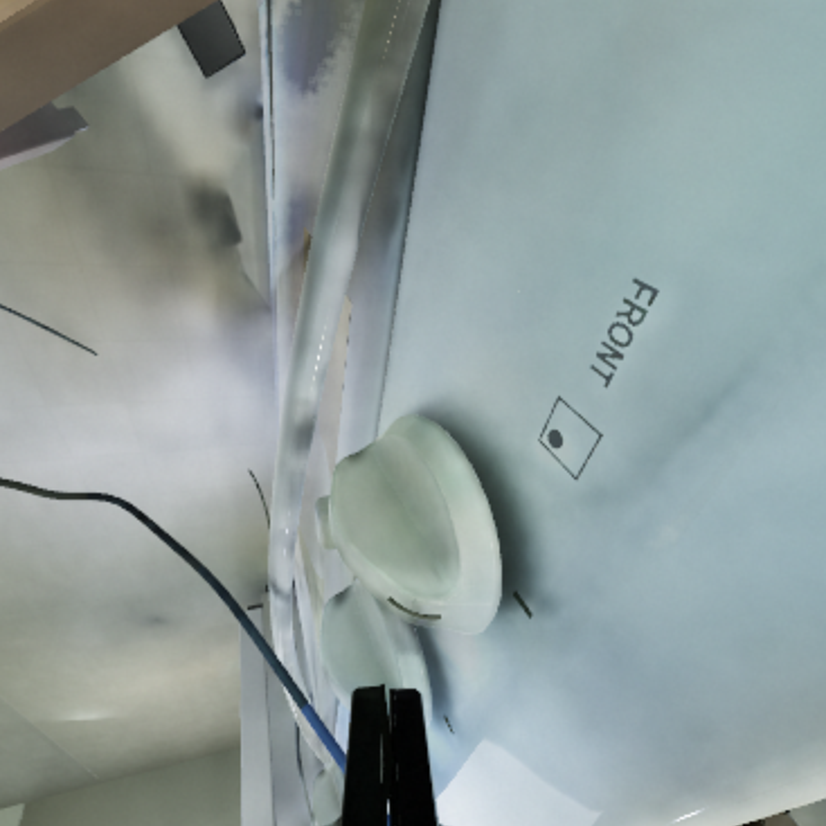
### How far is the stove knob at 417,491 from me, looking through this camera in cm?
9.9

